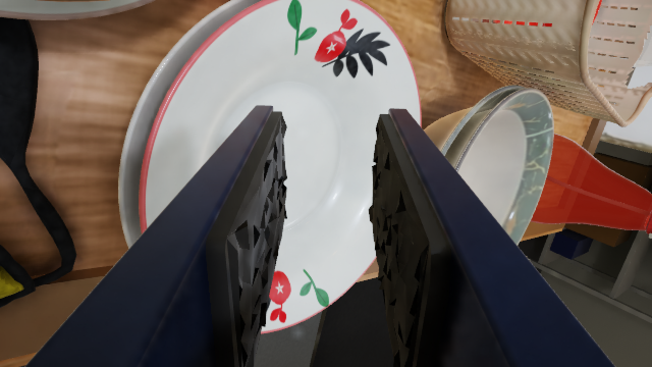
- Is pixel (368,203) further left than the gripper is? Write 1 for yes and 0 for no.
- 0
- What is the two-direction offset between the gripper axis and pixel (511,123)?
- right: 15.1 centimeters / down: 6.5 centimeters
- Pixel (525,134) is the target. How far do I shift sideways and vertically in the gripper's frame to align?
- right: 16.6 centimeters / down: 7.6 centimeters
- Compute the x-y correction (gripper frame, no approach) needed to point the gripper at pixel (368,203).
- right: 2.6 centimeters / down: 10.1 centimeters
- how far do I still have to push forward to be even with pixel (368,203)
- ~18.0 centimeters
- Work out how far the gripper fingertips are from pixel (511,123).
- ~30.6 centimeters
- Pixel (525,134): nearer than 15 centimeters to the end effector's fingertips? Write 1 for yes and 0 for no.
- 0
